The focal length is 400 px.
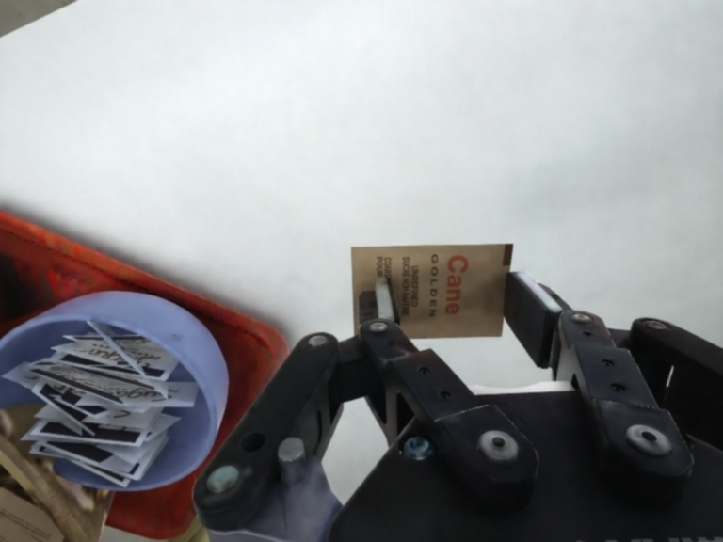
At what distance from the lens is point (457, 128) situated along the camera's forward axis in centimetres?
26.6

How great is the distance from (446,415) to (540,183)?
0.805 feet

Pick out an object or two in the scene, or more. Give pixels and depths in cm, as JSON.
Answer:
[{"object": "blue bowl", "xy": [116, 384], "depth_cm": 26.3}]

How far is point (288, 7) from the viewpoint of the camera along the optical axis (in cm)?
23.9

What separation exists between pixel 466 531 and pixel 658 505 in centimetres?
3.3

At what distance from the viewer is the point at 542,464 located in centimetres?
7.5

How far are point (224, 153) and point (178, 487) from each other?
12.43 inches

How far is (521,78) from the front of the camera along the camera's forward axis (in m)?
0.26

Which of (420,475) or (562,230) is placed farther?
(562,230)

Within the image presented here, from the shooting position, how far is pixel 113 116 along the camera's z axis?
0.26m

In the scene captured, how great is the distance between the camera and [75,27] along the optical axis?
0.792ft

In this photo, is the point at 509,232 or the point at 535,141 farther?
the point at 509,232

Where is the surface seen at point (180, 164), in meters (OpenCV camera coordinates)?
(-0.123, -0.073, 0.272)

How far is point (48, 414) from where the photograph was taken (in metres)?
0.24

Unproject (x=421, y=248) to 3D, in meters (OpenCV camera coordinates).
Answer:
(0.024, -0.009, 0.159)

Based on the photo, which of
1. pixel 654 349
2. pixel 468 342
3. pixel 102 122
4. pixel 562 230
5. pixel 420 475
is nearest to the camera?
pixel 420 475

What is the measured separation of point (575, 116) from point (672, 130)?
0.07 m

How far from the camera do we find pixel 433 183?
27.9cm
